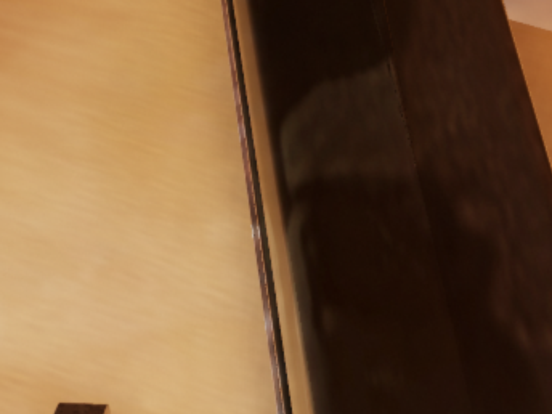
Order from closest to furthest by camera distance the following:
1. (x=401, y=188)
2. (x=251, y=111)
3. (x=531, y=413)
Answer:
1. (x=531, y=413)
2. (x=401, y=188)
3. (x=251, y=111)

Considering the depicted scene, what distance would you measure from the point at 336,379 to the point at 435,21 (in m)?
0.066

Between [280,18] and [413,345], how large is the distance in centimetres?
6.6

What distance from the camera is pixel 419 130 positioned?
22.7 centimetres

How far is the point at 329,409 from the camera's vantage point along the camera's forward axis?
202 mm

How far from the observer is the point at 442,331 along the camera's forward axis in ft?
0.675

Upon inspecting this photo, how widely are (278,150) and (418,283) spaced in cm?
3.4

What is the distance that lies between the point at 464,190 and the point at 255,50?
46 millimetres

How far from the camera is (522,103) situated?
22.8 cm

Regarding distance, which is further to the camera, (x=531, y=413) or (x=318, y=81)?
(x=318, y=81)

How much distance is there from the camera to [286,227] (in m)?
0.222

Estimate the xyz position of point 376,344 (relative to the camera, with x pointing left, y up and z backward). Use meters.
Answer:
(-0.014, -0.019, -0.206)

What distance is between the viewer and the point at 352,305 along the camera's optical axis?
211 mm

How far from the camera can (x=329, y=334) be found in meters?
0.209

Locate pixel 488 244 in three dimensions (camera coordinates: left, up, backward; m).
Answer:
(-0.031, -0.005, -0.213)

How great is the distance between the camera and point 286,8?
0.805 feet

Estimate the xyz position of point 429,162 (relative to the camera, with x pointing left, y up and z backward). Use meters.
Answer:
(-0.023, 0.007, -0.223)

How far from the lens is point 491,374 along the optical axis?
20.1 cm

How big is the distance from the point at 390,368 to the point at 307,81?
0.054 meters

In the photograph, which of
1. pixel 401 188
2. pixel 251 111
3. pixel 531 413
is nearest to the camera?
pixel 531 413

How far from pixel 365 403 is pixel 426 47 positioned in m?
0.064

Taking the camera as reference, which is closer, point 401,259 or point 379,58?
point 401,259
